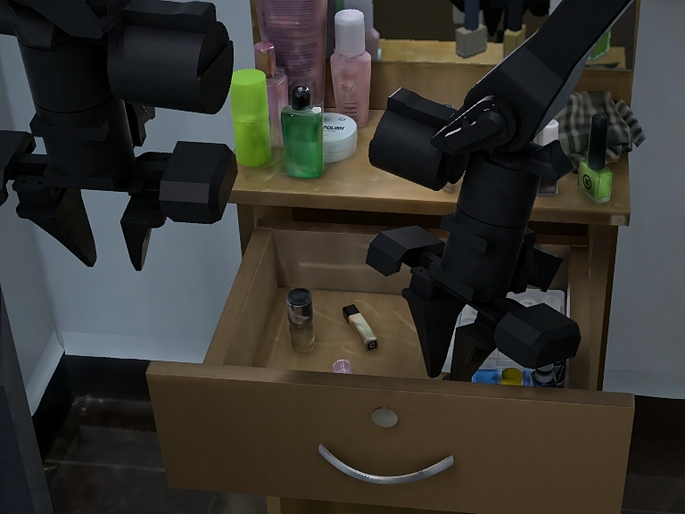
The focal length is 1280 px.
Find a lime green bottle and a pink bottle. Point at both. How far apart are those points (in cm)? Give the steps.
Lime green bottle: at (254, 140), depth: about 120.0 cm
Pink bottle: at (354, 88), depth: about 125.0 cm
Offset in the image plane: about 10.9 cm
Depth offset = 125.0 - 120.0 = 5.0 cm
Total distance = sqrt(offset in the image plane^2 + depth offset^2) = sqrt(10.9^2 + 5.0^2) = 12.0 cm
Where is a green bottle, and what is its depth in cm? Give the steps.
Location: (305, 161)
Edges: (282, 141), (323, 141)
Span in the image = 323 - 282 = 41 px
Actual span: about 3.8 cm
Depth = focal length * actual span / span in the image = 1280 * 3.8 / 41 = 118.6 cm
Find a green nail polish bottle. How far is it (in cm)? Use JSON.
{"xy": [598, 193], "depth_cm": 113.3}
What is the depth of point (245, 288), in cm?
114.3
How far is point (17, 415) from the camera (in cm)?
102.9
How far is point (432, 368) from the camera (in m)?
1.042
